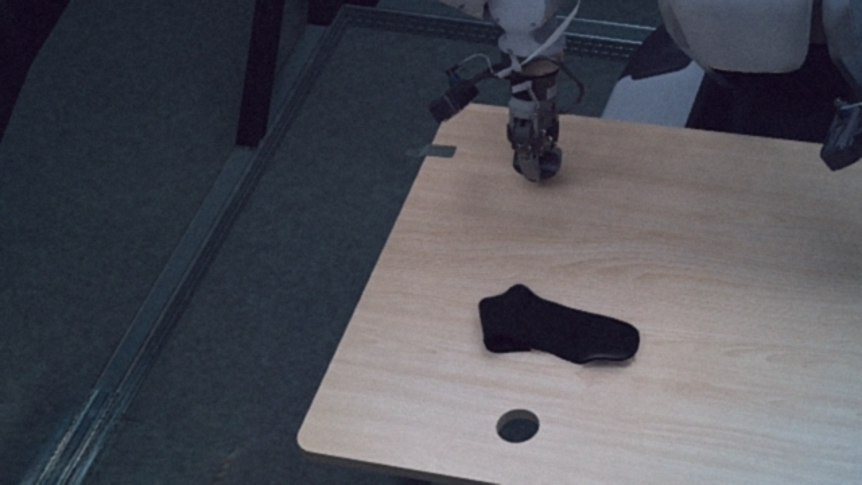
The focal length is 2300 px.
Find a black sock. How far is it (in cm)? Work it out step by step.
Pixel: (538, 325)
Opposite edges: (479, 314), (639, 337)
Size in pixels = √((639 - 479)² + (337 - 314)²) = 162 px
Actual size ≈ 19.1 cm
Distance = focal length × actual size / size in pixels = 2300 × 19.1 / 162 = 271.2 cm
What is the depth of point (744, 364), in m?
2.634
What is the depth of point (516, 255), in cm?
280.9
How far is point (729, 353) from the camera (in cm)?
264.8
